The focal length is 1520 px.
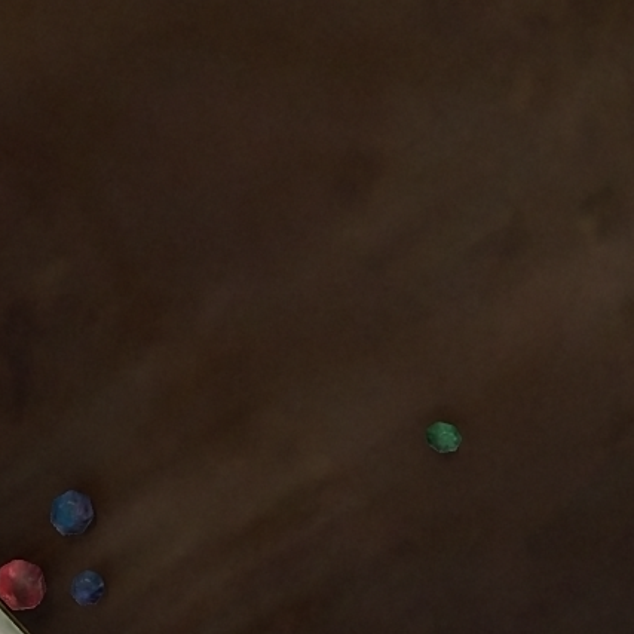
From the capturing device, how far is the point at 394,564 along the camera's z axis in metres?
0.202

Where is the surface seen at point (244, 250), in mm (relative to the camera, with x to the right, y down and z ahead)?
(-9, -8, 191)

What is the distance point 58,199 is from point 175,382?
2.8cm

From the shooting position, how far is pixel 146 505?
0.201 metres

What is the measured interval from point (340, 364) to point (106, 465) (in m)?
0.034

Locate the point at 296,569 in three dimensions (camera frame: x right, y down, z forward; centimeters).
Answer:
(-0.3, 3.4, 20.3)

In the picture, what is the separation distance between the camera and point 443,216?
0.621 ft

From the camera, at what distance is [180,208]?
190mm

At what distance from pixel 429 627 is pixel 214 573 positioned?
3.0 cm

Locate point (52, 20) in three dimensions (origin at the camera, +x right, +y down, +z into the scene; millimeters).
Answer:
(-32, -36, 185)

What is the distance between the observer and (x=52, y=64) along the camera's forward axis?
0.611 ft

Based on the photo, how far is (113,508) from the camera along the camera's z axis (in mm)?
202

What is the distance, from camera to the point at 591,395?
0.195m

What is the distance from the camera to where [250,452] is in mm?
199

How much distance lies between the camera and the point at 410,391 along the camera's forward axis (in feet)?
0.642
